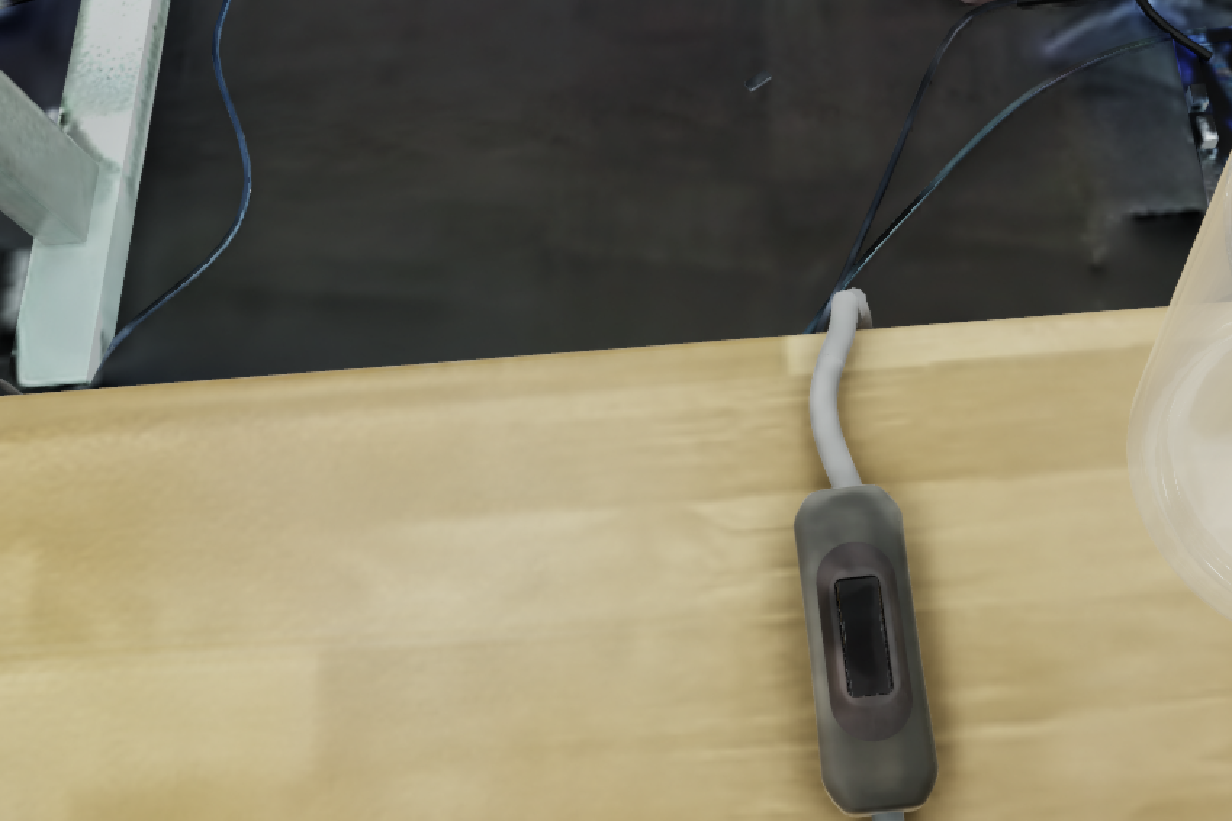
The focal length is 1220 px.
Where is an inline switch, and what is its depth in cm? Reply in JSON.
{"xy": [885, 681], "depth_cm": 22.4}
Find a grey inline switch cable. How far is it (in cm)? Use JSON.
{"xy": [829, 430], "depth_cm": 25.7}
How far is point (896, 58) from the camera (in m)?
1.182
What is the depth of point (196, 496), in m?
0.275
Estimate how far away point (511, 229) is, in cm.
116.0
